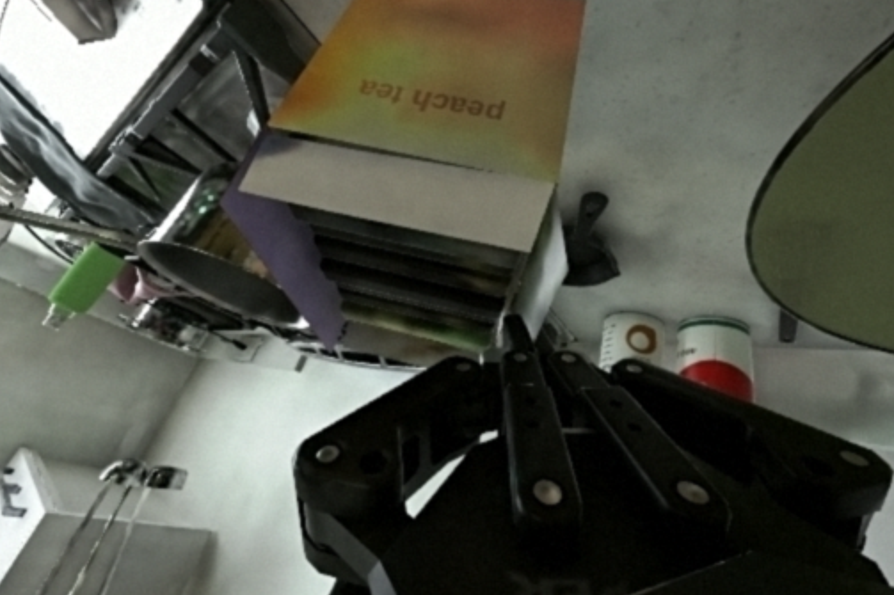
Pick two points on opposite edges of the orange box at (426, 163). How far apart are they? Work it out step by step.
Physical size ≈ 9.1 cm
Edges: (248, 151), (559, 172)
Apparent size = √((559 − 248)² + (172 − 151)²) = 312 px
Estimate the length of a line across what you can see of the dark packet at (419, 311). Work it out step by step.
Physical size ≈ 7.8 cm
Edges: (339, 293), (493, 328)
Apparent size = √((493 − 339)² + (328 − 293)²) = 158 px
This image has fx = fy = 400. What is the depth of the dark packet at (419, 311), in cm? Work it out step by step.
Distance = focal length × physical size ÷ apparent size = 400 × 7.8 ÷ 158 = 19.7 cm
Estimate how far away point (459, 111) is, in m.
0.125
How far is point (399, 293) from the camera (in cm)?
17.0
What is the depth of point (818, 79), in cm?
22.4
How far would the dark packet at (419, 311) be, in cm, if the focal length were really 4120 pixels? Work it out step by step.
Distance = focal length × physical size ÷ apparent size = 4120 × 7.8 ÷ 158 = 203.4 cm
